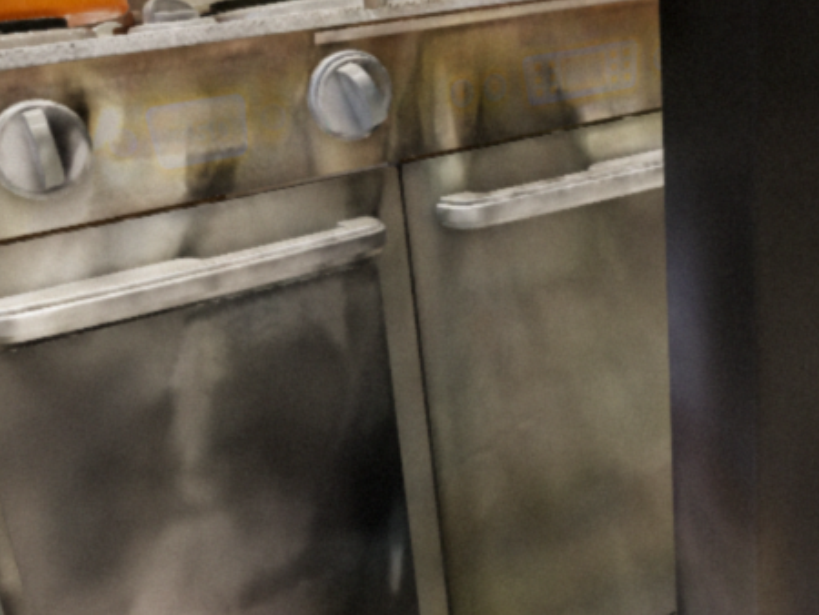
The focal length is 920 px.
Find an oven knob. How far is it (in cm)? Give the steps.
Position in the image: (40, 166)
Edges: (41, 101), (41, 194)
Size in the image = 194 - 101 = 93 px
True size ≈ 4.9 cm
Distance from the camera = focal length × true size / size in the image = 920 × 4.9 / 93 = 48.5 cm
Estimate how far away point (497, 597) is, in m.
0.718
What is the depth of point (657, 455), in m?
0.761
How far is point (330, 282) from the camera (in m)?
0.598
